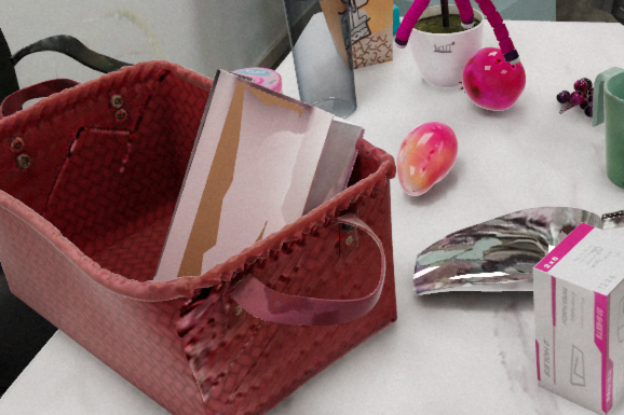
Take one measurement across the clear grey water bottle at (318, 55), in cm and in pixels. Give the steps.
True span ≈ 7.3 cm
Edges: (292, 58), (351, 53)
Apparent span = sqrt((351 - 292)^2 + (58 - 53)^2) = 59 px
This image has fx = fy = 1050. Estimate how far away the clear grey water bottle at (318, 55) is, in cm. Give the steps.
Distance = focal length * true span / apparent span = 1050 * 7.3 / 59 = 129.9 cm
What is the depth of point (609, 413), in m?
0.846
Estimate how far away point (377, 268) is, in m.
0.915
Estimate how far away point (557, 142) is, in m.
1.220
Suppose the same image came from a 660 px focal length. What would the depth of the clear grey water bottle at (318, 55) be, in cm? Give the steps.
Distance = focal length * true span / apparent span = 660 * 7.3 / 59 = 81.7 cm
